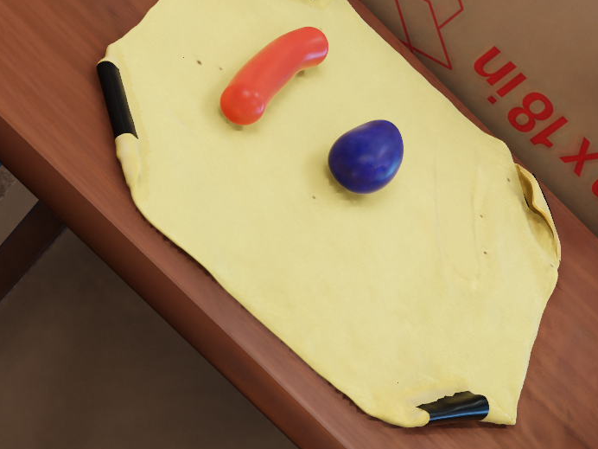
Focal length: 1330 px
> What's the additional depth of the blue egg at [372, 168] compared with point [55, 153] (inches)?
Approximately 3.8 inches.
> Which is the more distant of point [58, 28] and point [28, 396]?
My answer is point [28, 396].
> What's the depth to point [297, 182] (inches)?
29.4 inches from the camera.
